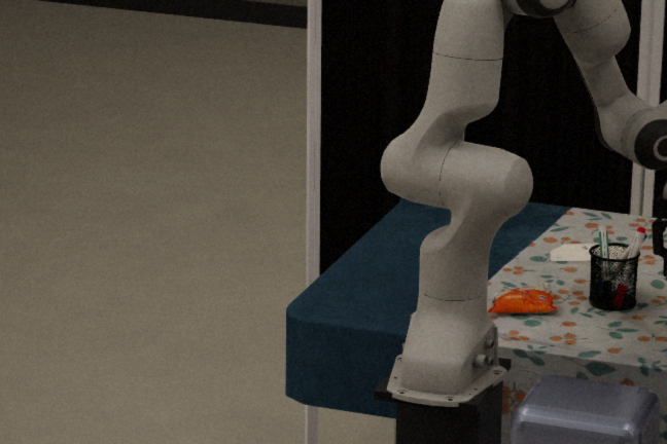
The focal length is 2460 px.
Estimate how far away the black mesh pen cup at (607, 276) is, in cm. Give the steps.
Actual span ≈ 8.0 cm
Opposite edges: (591, 276), (637, 277)
Span in the image = √((637 − 591)² + (277 − 276)²) = 46 px
Depth = focal length × actual span / span in the image = 2460 × 8.0 / 46 = 427.8 cm
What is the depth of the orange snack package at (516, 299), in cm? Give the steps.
Actual span ≈ 10.8 cm
Opposite edges: (493, 301), (552, 296)
Span in the image = √((552 − 493)² + (301 − 296)²) = 59 px
Depth = focal length × actual span / span in the image = 2460 × 10.8 / 59 = 450.3 cm
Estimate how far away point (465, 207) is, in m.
3.847
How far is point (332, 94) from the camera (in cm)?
510.9
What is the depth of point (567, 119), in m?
5.184
